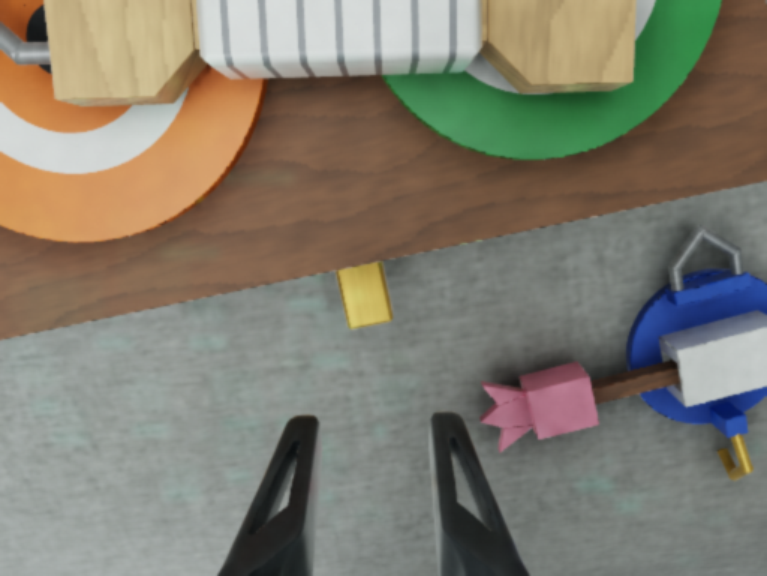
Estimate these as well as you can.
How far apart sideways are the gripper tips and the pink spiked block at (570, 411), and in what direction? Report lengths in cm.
right by 5.0 centimeters
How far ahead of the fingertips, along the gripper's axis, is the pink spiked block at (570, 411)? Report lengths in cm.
4.1 centimeters
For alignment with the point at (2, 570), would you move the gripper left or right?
left
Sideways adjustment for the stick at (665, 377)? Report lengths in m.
right by 0.076 meters
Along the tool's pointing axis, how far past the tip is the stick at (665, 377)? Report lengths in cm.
4.6 centimeters
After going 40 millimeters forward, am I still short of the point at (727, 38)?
no
